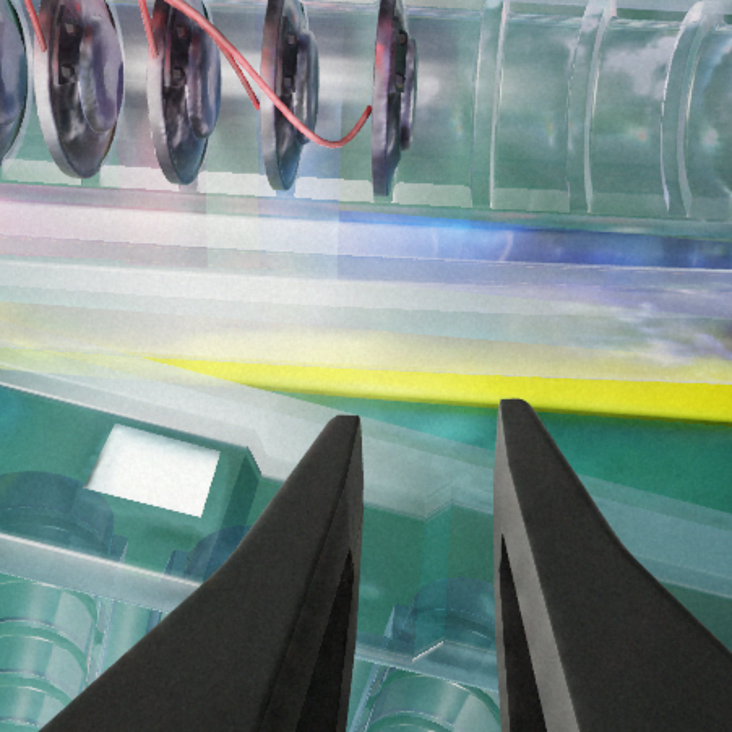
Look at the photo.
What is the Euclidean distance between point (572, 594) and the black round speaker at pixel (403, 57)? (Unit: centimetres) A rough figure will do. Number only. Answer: 13
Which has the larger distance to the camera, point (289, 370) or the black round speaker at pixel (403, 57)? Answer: point (289, 370)
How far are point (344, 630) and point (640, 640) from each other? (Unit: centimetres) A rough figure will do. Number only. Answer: 4
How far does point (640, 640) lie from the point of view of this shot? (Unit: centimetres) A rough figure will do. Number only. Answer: 7
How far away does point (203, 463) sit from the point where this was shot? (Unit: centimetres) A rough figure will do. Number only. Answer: 24
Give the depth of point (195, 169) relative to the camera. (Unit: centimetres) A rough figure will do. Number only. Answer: 21
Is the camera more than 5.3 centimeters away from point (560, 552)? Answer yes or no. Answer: yes
